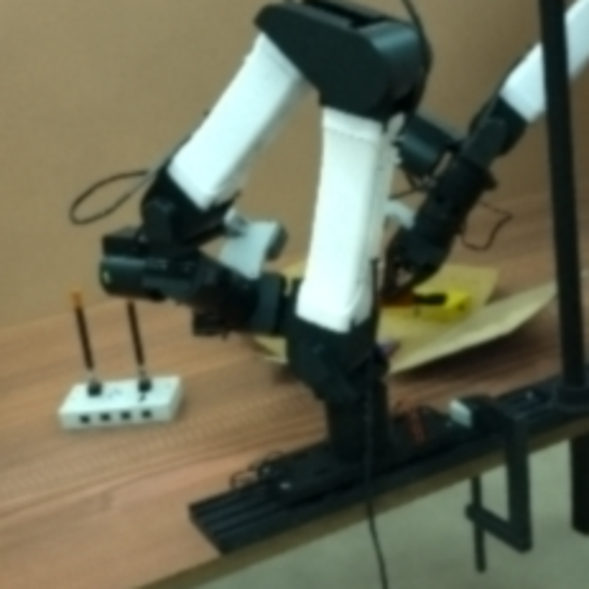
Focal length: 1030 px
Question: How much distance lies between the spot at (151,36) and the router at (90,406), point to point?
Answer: About 0.67 m

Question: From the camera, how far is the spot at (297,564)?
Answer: About 2.30 m

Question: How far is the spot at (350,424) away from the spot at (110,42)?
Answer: About 0.87 m

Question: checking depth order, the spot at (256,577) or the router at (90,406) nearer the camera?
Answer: The router at (90,406)

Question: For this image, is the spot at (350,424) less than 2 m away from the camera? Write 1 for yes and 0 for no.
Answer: 1

